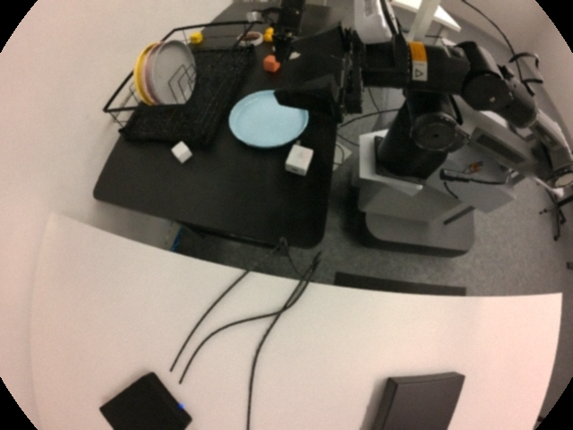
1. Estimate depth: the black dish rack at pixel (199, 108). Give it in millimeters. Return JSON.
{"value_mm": 514}
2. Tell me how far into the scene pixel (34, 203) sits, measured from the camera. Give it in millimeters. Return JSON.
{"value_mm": 296}
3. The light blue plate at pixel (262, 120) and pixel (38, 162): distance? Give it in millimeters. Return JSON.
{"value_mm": 578}
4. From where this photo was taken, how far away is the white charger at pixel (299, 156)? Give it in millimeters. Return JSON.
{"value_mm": 443}
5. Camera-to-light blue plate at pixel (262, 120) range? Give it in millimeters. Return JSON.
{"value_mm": 504}
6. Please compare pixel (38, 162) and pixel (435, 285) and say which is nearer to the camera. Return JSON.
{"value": "pixel (38, 162)"}
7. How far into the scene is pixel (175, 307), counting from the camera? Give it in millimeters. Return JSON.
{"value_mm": 292}
